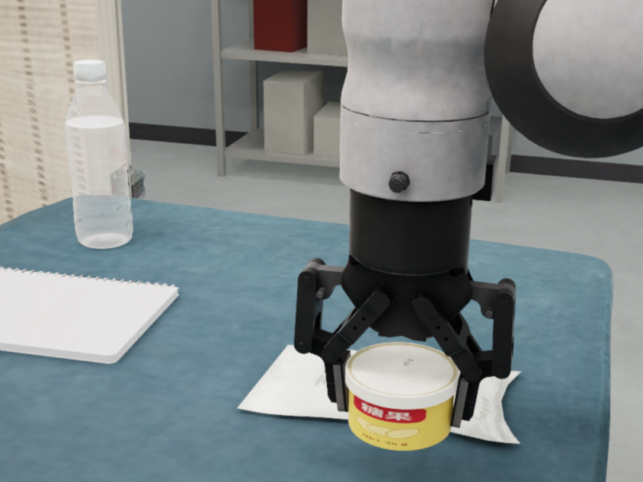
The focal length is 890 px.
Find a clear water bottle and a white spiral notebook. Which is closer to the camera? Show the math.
Clear water bottle: pixel (94, 172), depth ≈ 96.6 cm
White spiral notebook: pixel (74, 330), depth ≈ 79.9 cm
Compare the depths: 79.9 < 96.6
Closer to the camera: white spiral notebook
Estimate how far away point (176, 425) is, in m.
0.677
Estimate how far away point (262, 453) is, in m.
0.647
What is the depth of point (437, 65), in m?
0.473
